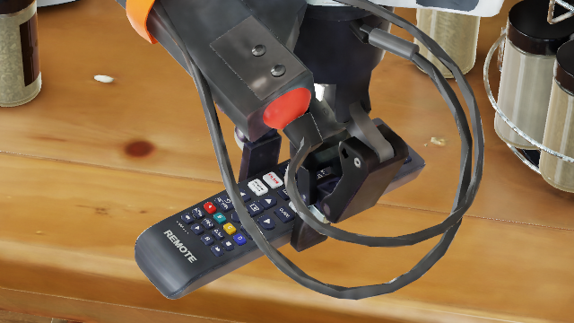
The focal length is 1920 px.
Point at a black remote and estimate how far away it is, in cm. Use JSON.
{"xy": [177, 242], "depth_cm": 101.3}
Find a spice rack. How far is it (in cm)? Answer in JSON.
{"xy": [531, 154], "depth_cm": 124.6}
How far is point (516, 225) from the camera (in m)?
1.203
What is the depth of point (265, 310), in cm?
116.6
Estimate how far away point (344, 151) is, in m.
0.961
